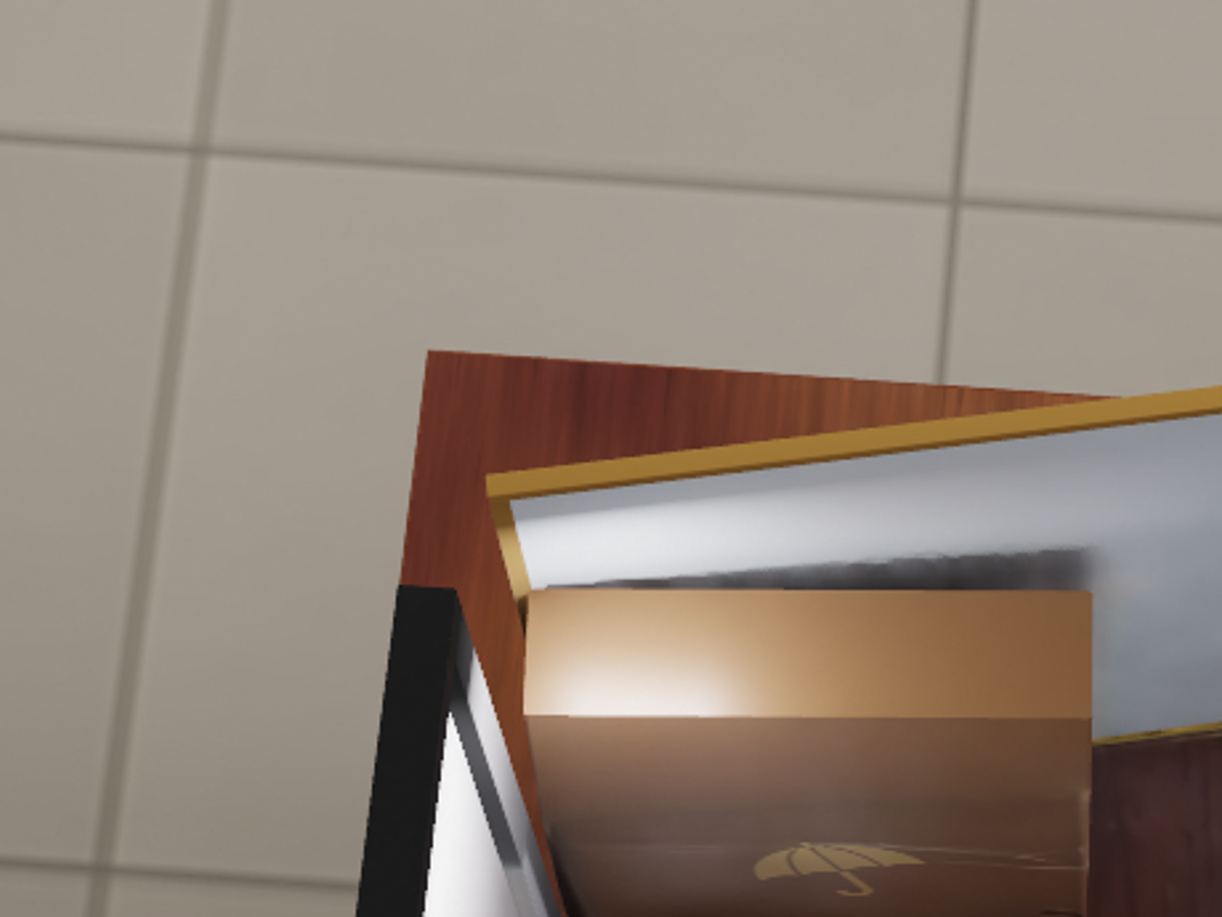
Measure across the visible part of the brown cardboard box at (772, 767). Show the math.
Real size ≈ 31.8 cm
Edges: (534, 767), (1091, 769)
Size in pixels = √((1091 - 534)² + (769 - 767)²) = 557 px
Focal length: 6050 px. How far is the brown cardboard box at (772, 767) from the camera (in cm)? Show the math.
Distance from the camera = focal length · real size / size in pixels = 6050 · 31.8 / 557 = 345.4 cm
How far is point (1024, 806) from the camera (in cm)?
351.0
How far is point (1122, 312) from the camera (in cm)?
474.2
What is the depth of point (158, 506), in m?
4.684
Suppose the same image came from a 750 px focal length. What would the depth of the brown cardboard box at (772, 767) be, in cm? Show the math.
Distance from the camera = focal length · real size / size in pixels = 750 · 31.8 / 557 = 42.8 cm
